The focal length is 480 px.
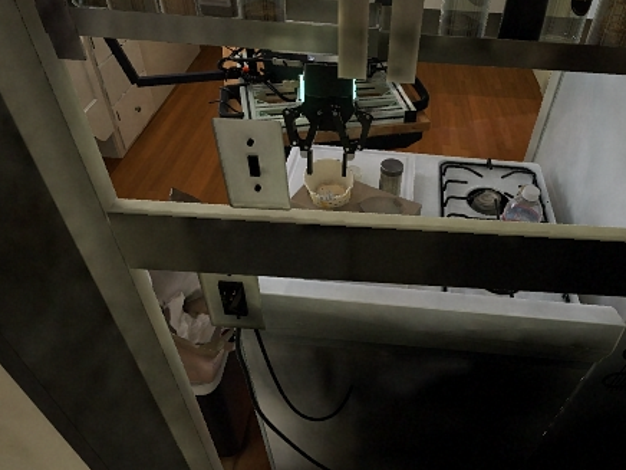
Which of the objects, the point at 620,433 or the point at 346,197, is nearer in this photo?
the point at 346,197

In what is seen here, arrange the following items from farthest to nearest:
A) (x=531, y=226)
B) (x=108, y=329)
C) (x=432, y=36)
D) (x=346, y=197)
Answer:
(x=346, y=197) > (x=108, y=329) > (x=531, y=226) > (x=432, y=36)

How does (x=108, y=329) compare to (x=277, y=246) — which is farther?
(x=108, y=329)

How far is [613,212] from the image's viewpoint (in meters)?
0.808

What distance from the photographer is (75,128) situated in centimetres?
54.5

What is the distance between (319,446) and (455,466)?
330 mm

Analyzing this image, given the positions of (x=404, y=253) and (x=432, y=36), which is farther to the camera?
(x=404, y=253)

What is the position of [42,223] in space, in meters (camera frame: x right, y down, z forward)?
(-0.303, -0.012, 0.589)

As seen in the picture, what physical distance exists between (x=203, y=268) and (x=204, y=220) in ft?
0.284

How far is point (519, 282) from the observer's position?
1.955ft

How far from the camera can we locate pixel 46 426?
0.712 meters

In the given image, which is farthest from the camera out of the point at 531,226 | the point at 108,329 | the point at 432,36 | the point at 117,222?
the point at 108,329

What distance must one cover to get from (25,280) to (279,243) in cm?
27.7

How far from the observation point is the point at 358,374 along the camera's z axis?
87.2 cm

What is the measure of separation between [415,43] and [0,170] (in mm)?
427

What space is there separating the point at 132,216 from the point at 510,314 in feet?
1.746

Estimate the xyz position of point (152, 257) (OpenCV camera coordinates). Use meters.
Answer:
(-0.205, 0.031, 0.657)

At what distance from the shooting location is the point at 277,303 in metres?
0.748

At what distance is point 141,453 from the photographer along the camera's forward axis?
0.872 metres

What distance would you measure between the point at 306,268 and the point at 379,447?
65.4cm

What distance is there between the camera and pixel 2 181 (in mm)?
526

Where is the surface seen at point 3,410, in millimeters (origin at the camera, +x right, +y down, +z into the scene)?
(-406, 235, 690)

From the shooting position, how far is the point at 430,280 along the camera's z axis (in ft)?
2.022
